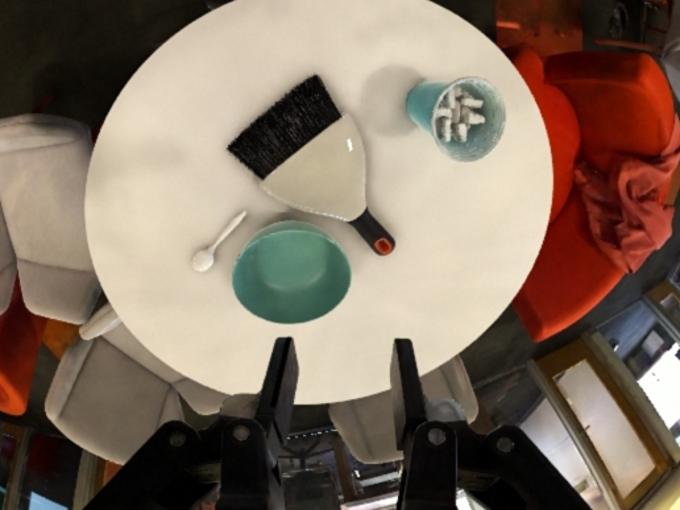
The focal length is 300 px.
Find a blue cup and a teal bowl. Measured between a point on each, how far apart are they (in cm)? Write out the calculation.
Blue cup: at (485, 133), depth ~ 31.8 cm
Teal bowl: at (278, 277), depth ~ 48.2 cm
Gap across the image ~ 33.3 cm
Depth gap = 48.2 - 31.8 = 16.4 cm
Distance = sqrt(gap across the image**2 + depth gap**2) = sqrt(33.3**2 + 16.4**2) = 37.1 cm
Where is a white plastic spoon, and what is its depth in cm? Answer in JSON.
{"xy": [206, 261], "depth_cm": 42.3}
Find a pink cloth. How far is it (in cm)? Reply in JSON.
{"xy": [626, 227], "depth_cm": 71.2}
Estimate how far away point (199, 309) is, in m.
0.491
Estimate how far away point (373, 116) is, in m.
0.377
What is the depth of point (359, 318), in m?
0.587
